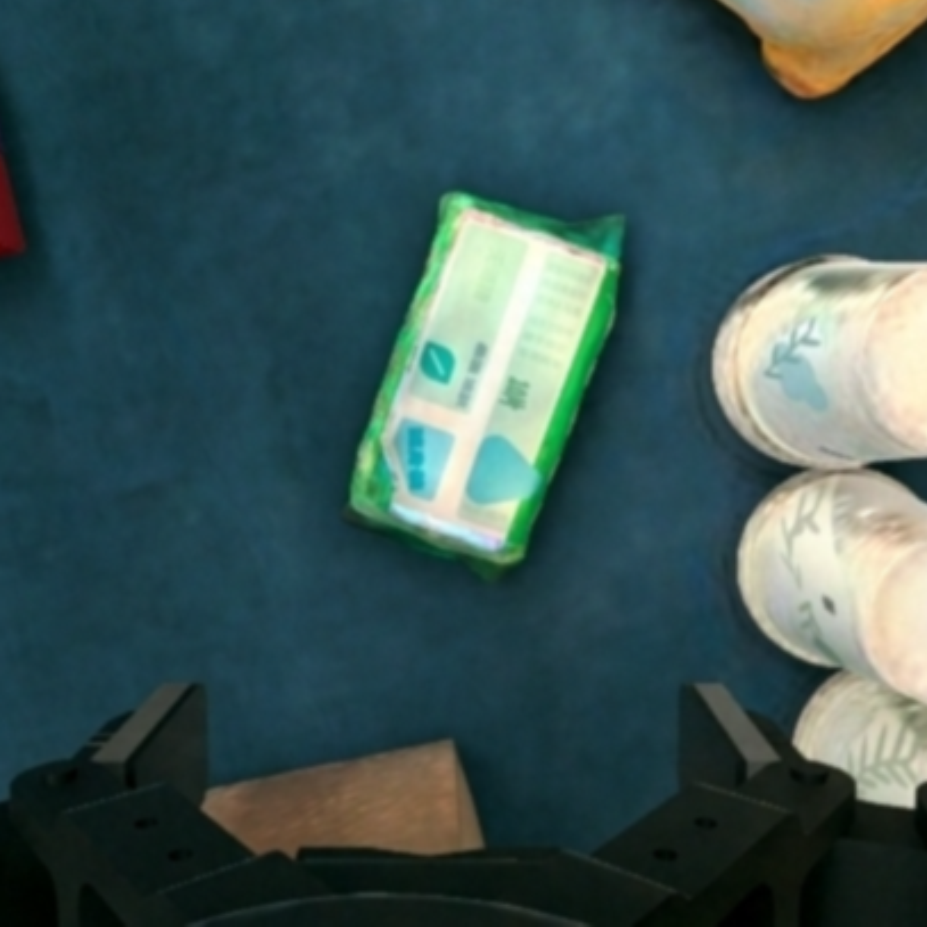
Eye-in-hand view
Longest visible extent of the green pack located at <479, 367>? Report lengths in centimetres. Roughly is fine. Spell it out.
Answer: Thirteen centimetres
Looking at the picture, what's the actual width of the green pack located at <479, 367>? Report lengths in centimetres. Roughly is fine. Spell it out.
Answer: Seven centimetres
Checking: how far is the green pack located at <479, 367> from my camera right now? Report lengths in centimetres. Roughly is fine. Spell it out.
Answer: Thirty-four centimetres
